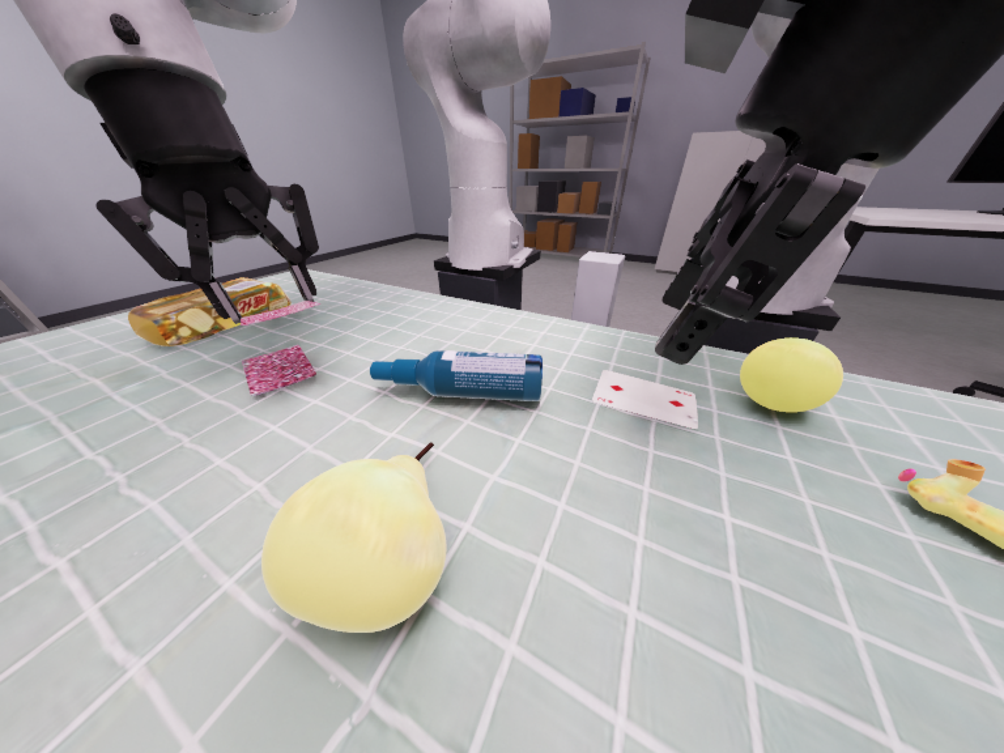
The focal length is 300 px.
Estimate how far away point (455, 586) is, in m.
0.153
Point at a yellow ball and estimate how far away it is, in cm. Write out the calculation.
Position in the image: (803, 365)
Edges: (791, 338), (791, 411)
Size in pixels = 411 - 338 = 73 px
Actual size ≈ 5.9 cm
Distance from the camera = focal length * actual size / size in pixels = 300 * 5.9 / 73 = 24.2 cm
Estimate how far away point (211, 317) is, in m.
0.377
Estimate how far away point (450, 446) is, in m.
0.231
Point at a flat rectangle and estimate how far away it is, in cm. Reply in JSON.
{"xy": [629, 396], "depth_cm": 27.6}
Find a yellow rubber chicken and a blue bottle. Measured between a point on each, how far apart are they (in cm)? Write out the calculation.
Yellow rubber chicken: pixel (948, 496), depth ≈ 17.3 cm
Blue bottle: pixel (451, 368), depth ≈ 25.2 cm
Gap in the image plane ≈ 31.3 cm
Depth gap = 25.2 - 17.3 = 7.9 cm
Total distance = sqrt(gap in the image plane^2 + depth gap^2) = sqrt(31.3^2 + 7.9^2) = 32.3 cm
